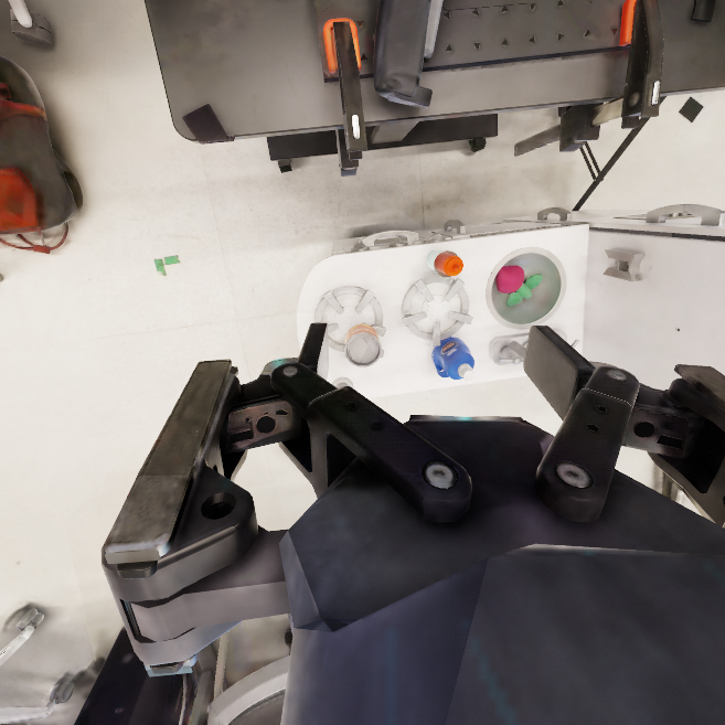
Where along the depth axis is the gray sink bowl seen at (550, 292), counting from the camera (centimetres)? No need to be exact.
75

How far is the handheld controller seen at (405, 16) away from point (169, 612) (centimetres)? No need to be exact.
37

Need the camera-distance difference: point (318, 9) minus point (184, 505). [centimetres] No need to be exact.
20

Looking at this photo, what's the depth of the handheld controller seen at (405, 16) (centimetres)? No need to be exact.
25

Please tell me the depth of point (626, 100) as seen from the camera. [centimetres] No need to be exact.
31

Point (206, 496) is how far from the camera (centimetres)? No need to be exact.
7

